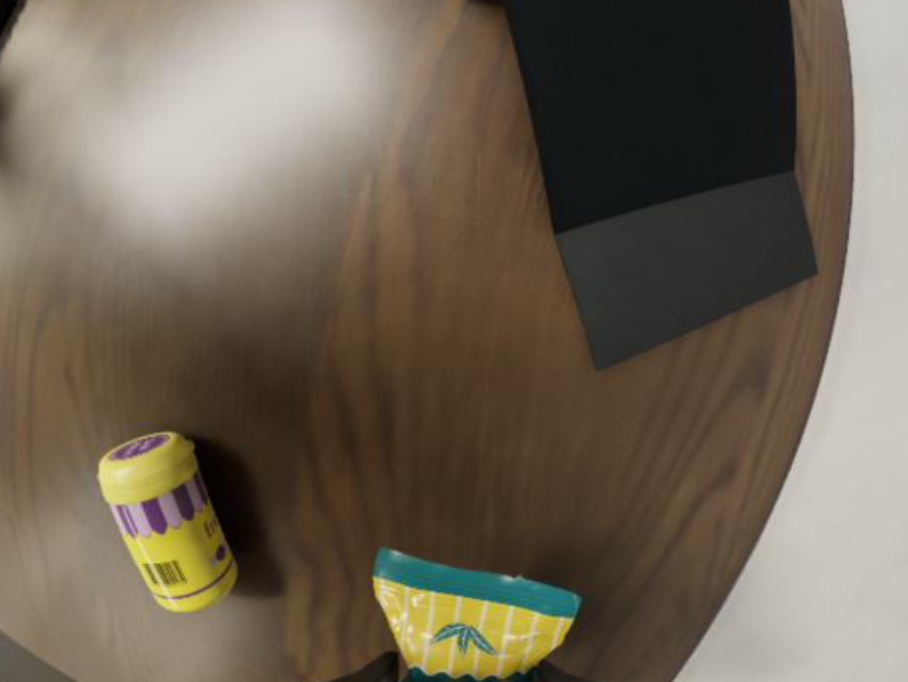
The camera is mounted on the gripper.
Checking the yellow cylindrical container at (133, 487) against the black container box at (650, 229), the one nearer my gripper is the yellow cylindrical container.
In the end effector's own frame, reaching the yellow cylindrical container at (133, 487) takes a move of 157 mm to the left, 62 mm up and 11 mm forward.
